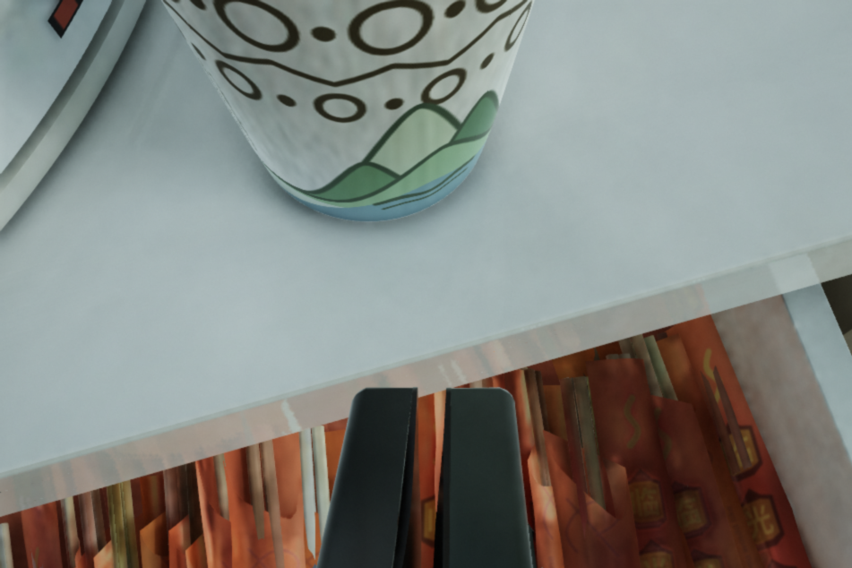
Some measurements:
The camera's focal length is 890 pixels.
- how far to strafe and how far to raise or lower to aim at the long orange packet located at 208,492
- The move is 86 mm left and 138 mm down.
- What's the distance from the claw tips to the red-orange packet located at 621,401?
- Approximately 245 mm.
- Which of the two, the spot at pixel 794,172 or the spot at pixel 481,200, is closer to the fingers of the gripper?
- My pick is the spot at pixel 481,200.
